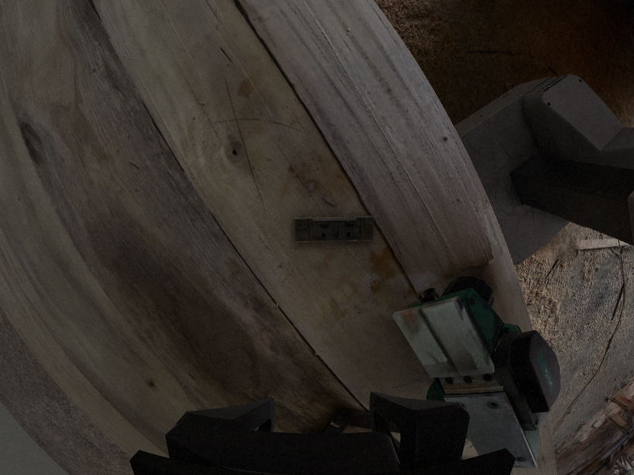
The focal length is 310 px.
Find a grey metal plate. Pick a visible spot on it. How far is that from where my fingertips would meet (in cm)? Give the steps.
Where the fingertips would meet: pixel (322, 405), depth ~ 15.0 cm
Grey metal plate: pixel (328, 228), depth ~ 32.1 cm
Ahead = object depth - fingertip depth = 32.1 - 15.0 = 17.1 cm
Right of the fingertips ~ 0.7 cm
Down from the fingertips ~ -9.2 cm
Straight-line distance = sqrt(ahead**2 + right**2 + down**2) = sqrt(17.1**2 + 0.7**2 + (-9.2)**2) = 19.4 cm
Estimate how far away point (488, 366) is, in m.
0.224
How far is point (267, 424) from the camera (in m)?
0.134
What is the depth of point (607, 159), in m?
0.582
